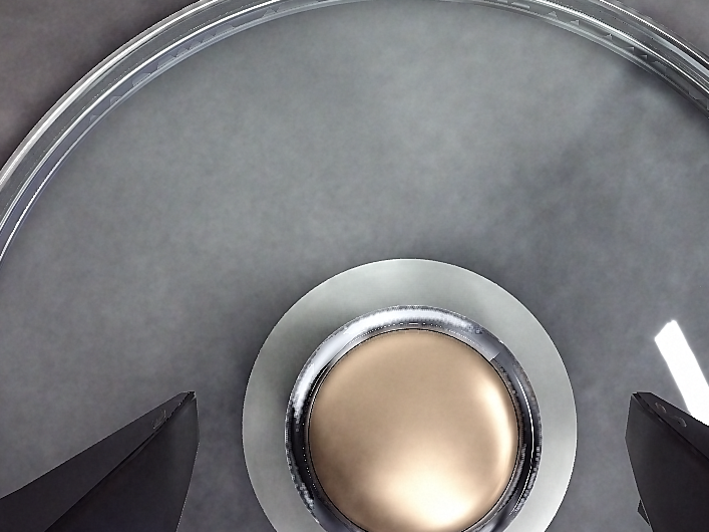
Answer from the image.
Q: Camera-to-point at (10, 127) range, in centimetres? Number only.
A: 20.8
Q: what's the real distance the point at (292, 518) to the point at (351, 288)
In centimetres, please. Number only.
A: 4.9
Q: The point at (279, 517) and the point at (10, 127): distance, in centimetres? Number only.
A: 12.8
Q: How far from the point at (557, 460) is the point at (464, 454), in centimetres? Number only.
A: 3.6
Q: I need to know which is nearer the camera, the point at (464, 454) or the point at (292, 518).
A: point at (464, 454)
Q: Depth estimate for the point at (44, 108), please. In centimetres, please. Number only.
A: 20.9
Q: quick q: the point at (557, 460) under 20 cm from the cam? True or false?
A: true
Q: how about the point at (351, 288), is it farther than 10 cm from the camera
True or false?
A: true
